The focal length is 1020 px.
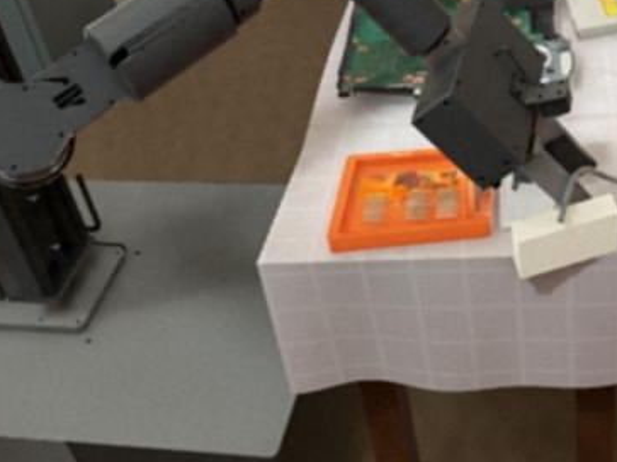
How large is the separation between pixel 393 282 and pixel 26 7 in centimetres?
187.8

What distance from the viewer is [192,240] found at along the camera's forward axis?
1.61m

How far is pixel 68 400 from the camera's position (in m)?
1.39

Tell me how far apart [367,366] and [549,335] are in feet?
0.59

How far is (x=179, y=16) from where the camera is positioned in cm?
75.1

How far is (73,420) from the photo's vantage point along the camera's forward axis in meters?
1.36

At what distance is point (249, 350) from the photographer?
140.1 cm

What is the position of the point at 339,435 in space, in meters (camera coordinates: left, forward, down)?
(-0.046, 1.518, 0.306)

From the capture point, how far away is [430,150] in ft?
3.11

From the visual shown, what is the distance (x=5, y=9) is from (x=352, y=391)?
1434 millimetres

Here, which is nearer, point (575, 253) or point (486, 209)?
point (575, 253)

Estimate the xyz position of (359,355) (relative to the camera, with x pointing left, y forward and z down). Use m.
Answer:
(-0.049, 0.967, 0.119)

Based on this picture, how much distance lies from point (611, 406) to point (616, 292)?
0.715 ft

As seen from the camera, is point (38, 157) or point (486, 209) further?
point (486, 209)

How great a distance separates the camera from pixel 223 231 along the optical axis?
1.61 metres

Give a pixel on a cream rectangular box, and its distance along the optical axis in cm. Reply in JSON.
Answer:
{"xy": [544, 248], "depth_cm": 80.2}

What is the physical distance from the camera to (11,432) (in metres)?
1.37

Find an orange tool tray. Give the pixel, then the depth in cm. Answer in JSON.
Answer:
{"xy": [381, 170], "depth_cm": 95.2}
